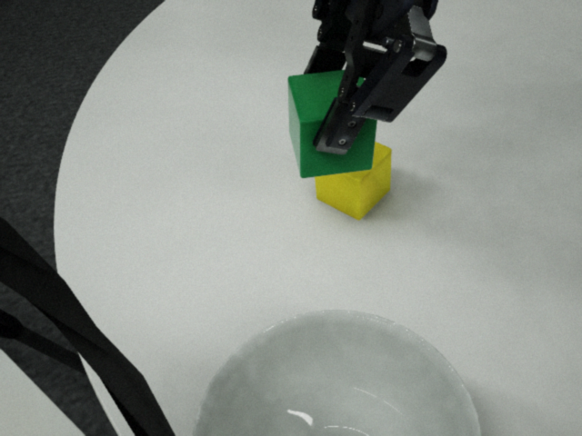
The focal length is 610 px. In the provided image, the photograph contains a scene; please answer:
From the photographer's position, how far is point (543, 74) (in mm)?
659

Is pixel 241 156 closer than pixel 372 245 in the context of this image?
No

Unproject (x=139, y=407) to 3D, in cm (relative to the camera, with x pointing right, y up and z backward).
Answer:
(-4.4, -5.5, -17.6)

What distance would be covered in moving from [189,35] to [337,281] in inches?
17.49

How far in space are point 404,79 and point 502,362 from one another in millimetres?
227

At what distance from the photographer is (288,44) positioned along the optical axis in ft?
2.458

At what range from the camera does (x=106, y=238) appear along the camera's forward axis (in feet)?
1.805

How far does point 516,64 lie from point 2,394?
23.50 inches

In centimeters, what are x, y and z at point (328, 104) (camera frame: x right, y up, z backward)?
(2.4, 7.1, -38.3)

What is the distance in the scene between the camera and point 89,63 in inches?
86.17

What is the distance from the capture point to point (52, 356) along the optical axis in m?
0.810

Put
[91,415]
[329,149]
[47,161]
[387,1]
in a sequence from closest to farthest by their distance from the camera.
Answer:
[387,1] < [329,149] < [91,415] < [47,161]

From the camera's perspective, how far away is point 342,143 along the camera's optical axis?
14.75 inches

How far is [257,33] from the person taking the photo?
776 millimetres

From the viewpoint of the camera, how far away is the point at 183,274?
0.513 m

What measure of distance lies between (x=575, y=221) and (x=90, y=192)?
444mm

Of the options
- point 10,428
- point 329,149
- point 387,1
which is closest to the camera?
point 387,1

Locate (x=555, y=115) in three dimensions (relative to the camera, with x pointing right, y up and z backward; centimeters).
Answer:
(26.4, 10.2, -60.9)

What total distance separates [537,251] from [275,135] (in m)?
0.279

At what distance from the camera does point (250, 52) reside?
2.447 feet

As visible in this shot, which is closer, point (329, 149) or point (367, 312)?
point (329, 149)

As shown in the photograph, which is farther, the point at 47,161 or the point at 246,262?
the point at 47,161

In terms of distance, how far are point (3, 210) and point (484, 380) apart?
157.8cm
